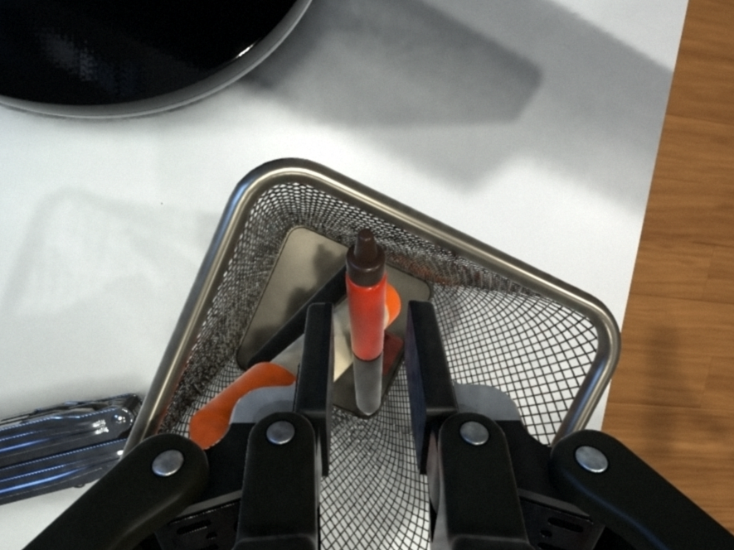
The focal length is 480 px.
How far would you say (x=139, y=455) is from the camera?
0.08m

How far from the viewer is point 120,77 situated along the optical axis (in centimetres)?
17.2

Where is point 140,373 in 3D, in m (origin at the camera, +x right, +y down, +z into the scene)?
(-0.098, 0.043, 0.206)

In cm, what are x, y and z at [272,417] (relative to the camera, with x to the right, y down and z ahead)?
(-1.7, 2.6, 8.8)

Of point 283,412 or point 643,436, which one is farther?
point 643,436

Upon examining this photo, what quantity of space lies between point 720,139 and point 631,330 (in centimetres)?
43.4

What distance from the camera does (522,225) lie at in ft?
0.73

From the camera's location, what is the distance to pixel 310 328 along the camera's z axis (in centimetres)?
11.4

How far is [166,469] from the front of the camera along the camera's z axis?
0.08m

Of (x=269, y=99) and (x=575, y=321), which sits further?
(x=575, y=321)

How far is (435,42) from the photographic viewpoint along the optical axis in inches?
8.04

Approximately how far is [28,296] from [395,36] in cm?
18.5

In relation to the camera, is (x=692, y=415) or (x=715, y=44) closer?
(x=715, y=44)

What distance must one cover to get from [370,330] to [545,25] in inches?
6.36

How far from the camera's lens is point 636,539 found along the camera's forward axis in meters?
0.07

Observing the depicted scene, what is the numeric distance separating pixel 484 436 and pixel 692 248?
119.0 cm

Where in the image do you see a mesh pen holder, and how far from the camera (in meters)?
(311, 264), 0.209 meters

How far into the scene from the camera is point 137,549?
0.277 ft
